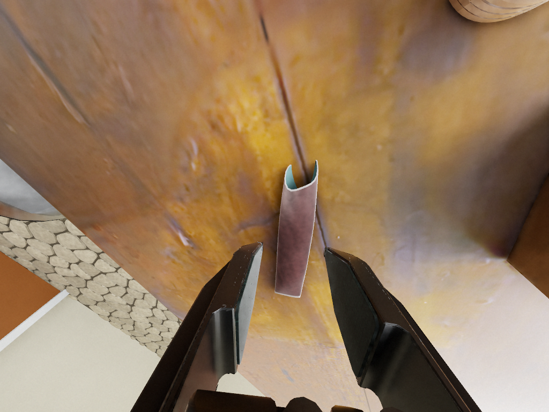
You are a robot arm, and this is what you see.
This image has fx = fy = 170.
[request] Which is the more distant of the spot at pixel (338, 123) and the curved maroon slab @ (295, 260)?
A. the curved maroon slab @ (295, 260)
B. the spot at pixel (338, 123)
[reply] A
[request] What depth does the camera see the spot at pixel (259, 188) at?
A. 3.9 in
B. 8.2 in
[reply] A
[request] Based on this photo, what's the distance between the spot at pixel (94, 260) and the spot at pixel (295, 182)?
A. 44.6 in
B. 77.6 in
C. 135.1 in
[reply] B
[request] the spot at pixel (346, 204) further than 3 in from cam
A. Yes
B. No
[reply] A
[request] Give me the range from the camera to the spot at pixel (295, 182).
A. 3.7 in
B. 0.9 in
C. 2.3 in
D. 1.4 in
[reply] A
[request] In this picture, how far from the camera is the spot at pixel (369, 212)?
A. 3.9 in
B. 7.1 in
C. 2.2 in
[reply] A
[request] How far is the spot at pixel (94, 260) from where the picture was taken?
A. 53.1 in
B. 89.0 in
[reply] A
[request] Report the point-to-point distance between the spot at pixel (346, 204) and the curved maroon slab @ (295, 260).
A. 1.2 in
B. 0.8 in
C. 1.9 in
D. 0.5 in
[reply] C
